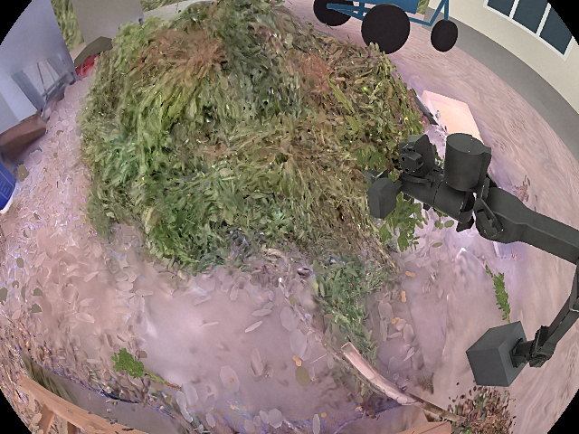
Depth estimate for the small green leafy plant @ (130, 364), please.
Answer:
440 mm
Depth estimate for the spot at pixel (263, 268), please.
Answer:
623 mm
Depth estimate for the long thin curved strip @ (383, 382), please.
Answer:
429 mm
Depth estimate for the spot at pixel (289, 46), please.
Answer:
509 mm
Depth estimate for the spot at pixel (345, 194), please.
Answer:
543 mm
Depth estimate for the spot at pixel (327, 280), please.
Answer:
579 mm
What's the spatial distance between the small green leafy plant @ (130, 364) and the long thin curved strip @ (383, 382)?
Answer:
662 mm
